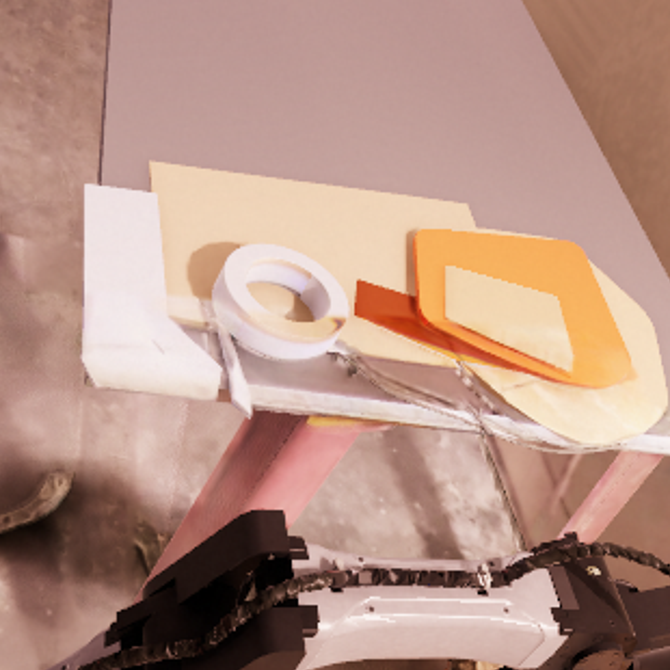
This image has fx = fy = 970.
Q1. What's farther from the viewpoint: pixel 340,117 or pixel 478,316?
A1. Pixel 340,117

Q2. Tell me how far it is between the flat orange panel near 597,364 and the cream rounded sheet near 597,416. No need to be exact. Say it as you would aloud.
A2. Six centimetres

Q3. Could you estimate how far the cream rounded sheet near 597,416 is from the camera? No need to be exact. Say it as you would aloud.
A3. Seventy-three centimetres

Q4. closest to cam between the flat orange panel near 597,364 and the grey-topped table near 359,3?
A4. The flat orange panel

Q5. Pixel 472,59 vs pixel 178,18, which is nearer the lens?
A5. Pixel 178,18

